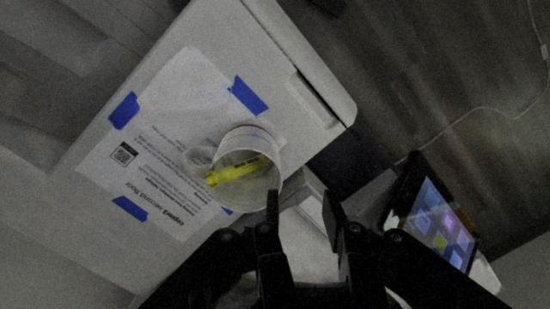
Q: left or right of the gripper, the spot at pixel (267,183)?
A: left
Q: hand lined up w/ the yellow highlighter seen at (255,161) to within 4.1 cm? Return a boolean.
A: false
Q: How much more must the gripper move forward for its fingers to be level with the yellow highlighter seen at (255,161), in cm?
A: approx. 15.9 cm
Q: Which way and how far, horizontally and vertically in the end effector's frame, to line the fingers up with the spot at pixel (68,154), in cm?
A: 34.0 cm to the left, 4.8 cm down
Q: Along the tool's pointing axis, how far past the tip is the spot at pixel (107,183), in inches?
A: approx. 8.1 in
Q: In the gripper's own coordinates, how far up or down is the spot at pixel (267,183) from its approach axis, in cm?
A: 7.0 cm down
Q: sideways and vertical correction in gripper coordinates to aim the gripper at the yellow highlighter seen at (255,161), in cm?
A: 4.4 cm to the left, 4.2 cm down
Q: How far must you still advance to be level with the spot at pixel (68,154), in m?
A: approx. 0.204 m
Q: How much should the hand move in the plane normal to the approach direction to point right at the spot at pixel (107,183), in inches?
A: 11.6 in to the left, 4.0 in down
